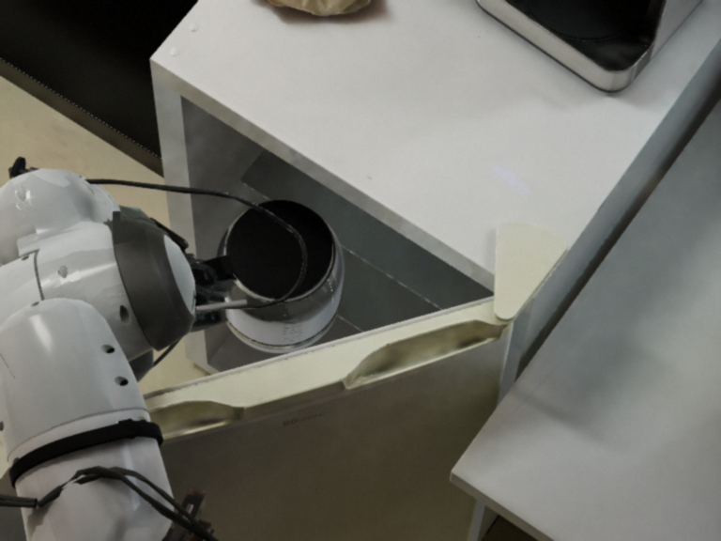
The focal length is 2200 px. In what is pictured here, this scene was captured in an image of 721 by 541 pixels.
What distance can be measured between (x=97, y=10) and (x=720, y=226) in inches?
47.02

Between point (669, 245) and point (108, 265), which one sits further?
point (669, 245)

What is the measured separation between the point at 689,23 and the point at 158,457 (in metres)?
0.957

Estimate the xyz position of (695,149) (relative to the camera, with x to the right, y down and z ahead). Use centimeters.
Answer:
(37.1, -13.4, 243.8)

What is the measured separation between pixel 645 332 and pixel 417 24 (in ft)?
1.340

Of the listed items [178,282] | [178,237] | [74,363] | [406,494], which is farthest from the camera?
[406,494]

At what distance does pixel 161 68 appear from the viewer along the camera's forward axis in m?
2.318

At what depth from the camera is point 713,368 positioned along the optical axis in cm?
233.1

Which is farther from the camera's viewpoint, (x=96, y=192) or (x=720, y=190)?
(x=720, y=190)

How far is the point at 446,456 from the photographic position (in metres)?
2.501

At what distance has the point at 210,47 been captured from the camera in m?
2.323

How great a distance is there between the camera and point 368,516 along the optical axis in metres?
2.595

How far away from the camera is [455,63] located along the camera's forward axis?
91.49 inches

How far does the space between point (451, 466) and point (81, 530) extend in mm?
996

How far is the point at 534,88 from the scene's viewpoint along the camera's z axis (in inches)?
91.10

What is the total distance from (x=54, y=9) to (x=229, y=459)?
3.837 feet

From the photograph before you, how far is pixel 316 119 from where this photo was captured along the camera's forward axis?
90.22 inches

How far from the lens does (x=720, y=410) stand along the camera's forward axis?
2.311 meters

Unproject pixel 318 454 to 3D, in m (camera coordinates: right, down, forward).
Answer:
(-0.044, 0.195, 2.340)

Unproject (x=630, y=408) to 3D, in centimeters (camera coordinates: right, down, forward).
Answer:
(28.4, 14.4, 231.0)

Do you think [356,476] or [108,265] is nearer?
[108,265]

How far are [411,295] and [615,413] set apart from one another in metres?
0.609

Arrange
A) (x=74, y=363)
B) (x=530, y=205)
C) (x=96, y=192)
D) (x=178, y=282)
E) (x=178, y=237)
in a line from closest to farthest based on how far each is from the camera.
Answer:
(x=74, y=363), (x=178, y=282), (x=96, y=192), (x=530, y=205), (x=178, y=237)
